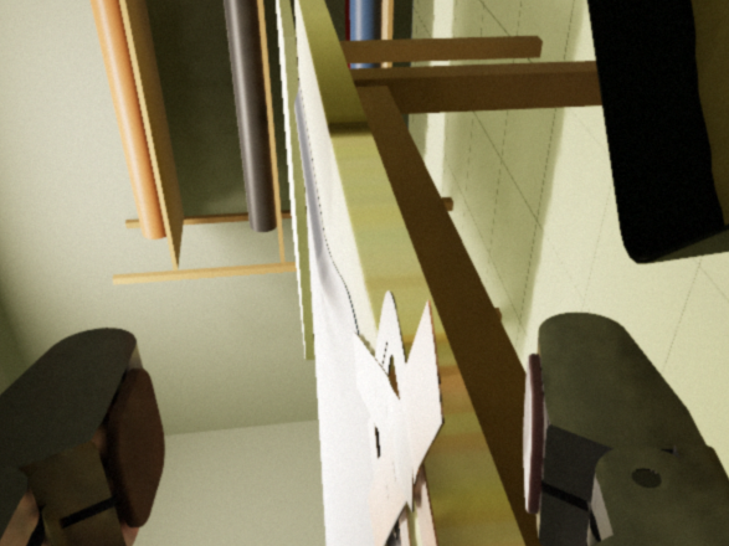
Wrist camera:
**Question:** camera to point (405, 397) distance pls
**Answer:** 0.228 metres

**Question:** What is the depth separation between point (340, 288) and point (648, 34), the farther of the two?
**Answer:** 0.208 metres

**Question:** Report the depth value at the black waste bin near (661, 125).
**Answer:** 0.716 metres

